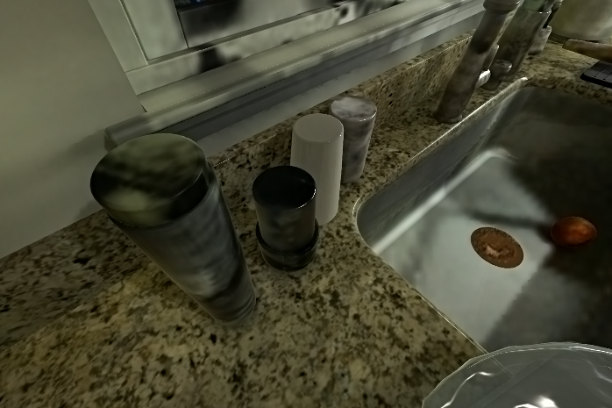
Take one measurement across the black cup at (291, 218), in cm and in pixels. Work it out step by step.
Actual span ≈ 6.6 cm
Edges: (257, 221), (314, 217)
Span in pixels = √((314 - 257)² + (221 - 217)²) = 57 px
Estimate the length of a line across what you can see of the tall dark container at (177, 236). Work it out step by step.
Actual span ≈ 6.7 cm
Edges: (151, 261), (221, 191)
Span in pixels = √((221 - 151)² + (261 - 191)²) = 99 px
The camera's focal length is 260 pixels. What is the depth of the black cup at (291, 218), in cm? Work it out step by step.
Depth = focal length × actual span / span in pixels = 260 × 6.6 / 57 = 30.1 cm
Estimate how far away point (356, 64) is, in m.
0.418
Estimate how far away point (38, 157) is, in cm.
23.9
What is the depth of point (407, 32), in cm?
43.7
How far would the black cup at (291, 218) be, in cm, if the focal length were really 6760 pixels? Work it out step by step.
Depth = focal length × actual span / span in pixels = 6760 × 6.6 / 57 = 782.7 cm
